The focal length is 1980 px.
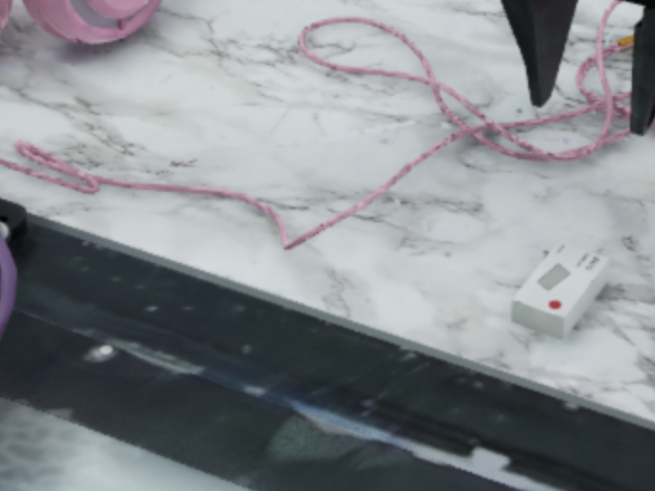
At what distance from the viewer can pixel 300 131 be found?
3.830ft

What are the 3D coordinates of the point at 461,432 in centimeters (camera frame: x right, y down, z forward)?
(6.6, 9.1, 97.0)

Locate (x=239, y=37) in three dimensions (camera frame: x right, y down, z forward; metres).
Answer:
(-0.055, -0.130, 1.248)

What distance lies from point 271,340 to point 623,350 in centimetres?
18.0

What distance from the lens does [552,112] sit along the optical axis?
1.174 meters

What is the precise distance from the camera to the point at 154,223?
3.625 ft

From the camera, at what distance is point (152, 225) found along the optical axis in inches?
43.45

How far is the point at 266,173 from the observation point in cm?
113.7

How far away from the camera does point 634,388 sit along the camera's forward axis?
3.238 feet

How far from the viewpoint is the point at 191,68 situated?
1223 millimetres

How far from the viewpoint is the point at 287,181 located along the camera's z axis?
113.0 cm

